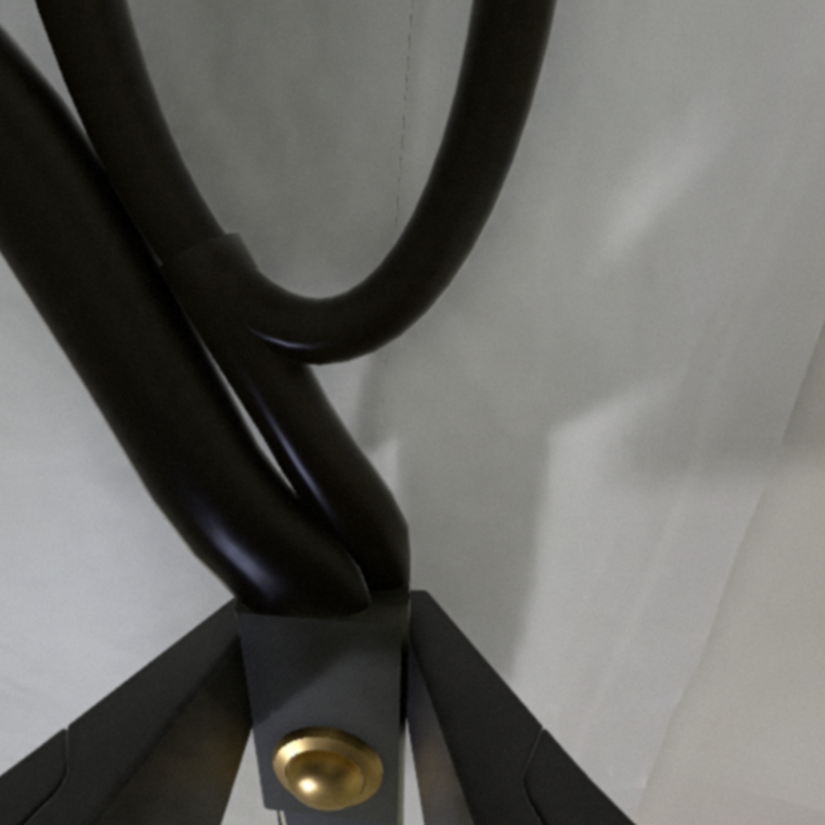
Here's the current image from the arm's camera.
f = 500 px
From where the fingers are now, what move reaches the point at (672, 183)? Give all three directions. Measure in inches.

2.2 inches to the right, 2.6 inches up, 1.2 inches forward

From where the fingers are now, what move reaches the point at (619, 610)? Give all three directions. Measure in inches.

2.6 inches to the right, 1.2 inches down, 1.1 inches forward

